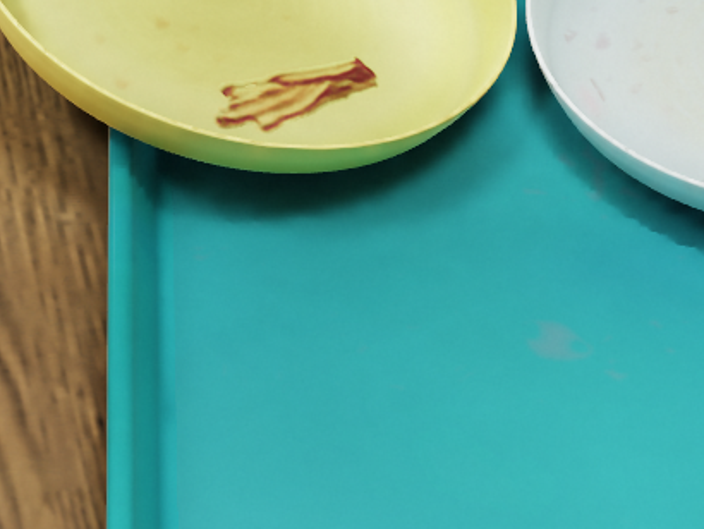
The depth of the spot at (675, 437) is 754 mm.
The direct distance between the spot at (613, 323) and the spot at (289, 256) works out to 101 mm.
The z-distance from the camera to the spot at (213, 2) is 848 mm.
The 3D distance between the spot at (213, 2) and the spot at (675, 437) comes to 217 mm.
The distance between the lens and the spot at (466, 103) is 813 mm.
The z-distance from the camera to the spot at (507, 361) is 769 mm.
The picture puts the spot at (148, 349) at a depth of 748 mm.
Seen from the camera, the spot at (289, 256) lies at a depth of 790 mm.
